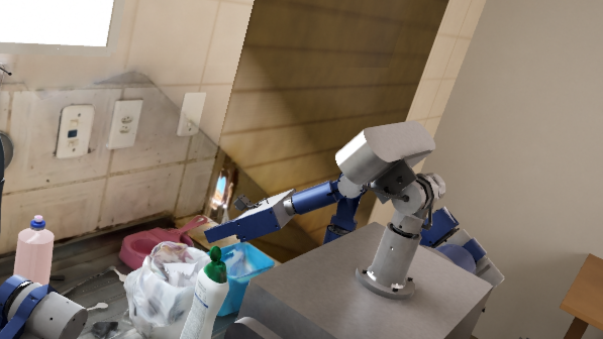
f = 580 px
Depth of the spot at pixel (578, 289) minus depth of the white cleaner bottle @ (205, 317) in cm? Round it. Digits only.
138

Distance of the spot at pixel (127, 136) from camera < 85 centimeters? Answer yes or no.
no

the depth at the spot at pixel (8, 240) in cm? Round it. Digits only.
123

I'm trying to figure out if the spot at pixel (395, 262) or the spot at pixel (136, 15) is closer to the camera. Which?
spot at pixel (395, 262)

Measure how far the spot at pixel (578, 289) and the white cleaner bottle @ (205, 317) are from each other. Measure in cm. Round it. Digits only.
193

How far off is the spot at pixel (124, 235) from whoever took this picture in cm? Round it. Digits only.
148

